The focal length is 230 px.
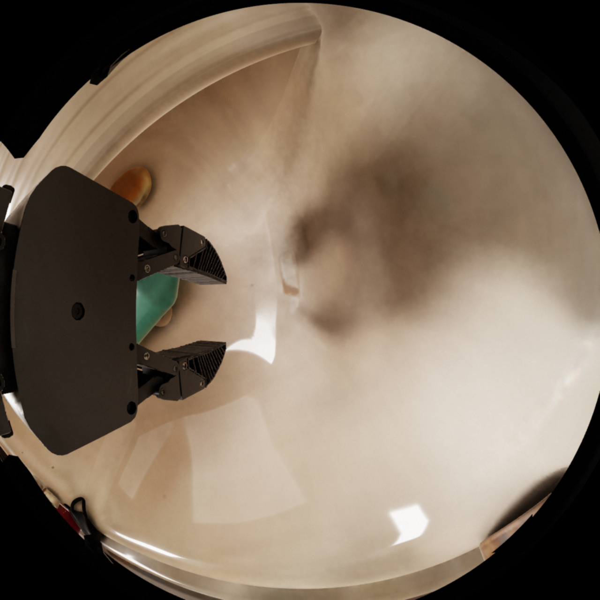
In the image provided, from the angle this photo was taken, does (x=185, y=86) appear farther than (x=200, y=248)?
No

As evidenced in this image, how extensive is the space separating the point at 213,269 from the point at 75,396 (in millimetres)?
133

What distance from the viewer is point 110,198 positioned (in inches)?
2.11

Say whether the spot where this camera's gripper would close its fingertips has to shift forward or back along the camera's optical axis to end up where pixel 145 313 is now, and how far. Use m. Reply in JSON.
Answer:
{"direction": "forward", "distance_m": 0.030}

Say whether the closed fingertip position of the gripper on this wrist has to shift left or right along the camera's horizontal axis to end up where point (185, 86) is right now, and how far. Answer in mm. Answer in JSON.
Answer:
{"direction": "right", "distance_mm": 23}

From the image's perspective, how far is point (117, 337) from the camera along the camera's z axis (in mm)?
61

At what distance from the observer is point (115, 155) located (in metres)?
0.079

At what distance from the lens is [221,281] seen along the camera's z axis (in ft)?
0.587

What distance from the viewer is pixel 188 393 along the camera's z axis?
122 millimetres

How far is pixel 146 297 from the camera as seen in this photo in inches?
8.29

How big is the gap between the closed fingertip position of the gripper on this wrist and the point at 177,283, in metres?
0.085

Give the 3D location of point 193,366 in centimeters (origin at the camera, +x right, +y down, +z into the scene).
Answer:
(-6.6, 4.2, 13.2)

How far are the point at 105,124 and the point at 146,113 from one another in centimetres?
2.5

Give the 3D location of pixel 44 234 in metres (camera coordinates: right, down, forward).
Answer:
(-0.064, -0.016, 0.031)

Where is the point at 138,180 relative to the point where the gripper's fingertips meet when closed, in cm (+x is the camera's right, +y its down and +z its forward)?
(-12.0, -15.5, 1.8)

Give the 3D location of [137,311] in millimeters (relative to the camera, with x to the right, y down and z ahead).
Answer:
(-180, 13, 215)

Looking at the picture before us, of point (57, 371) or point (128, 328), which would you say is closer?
point (57, 371)

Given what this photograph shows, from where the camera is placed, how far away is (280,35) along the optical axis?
5.4 centimetres

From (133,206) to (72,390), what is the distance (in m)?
0.065

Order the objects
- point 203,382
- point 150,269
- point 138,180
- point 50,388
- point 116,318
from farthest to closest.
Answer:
point 138,180 > point 203,382 > point 150,269 > point 116,318 > point 50,388

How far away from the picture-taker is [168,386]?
10.4 centimetres

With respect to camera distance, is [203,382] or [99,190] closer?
[99,190]

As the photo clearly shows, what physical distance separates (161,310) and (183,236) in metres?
0.149

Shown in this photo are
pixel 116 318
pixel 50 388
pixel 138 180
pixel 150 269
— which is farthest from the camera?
pixel 138 180

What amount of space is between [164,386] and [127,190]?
0.254 meters

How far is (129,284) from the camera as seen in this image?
0.220 ft
